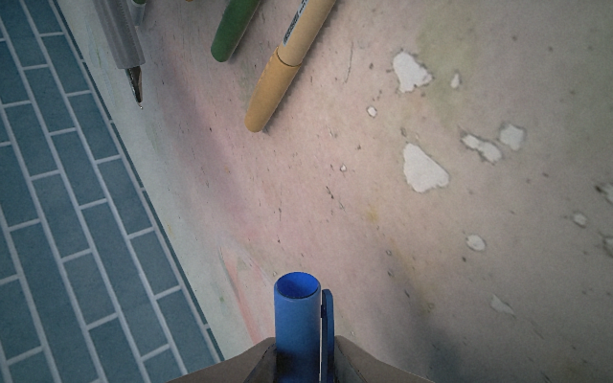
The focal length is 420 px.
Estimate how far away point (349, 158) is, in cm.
18.8
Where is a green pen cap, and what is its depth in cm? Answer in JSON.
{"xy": [230, 36], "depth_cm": 22.1}
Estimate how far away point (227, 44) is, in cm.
22.7
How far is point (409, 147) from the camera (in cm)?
15.6
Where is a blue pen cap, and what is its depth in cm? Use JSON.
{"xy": [305, 359], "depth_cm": 11.9}
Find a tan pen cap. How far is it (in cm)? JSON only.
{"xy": [273, 73], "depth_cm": 19.3}
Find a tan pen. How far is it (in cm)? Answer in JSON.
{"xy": [288, 48], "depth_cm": 17.9}
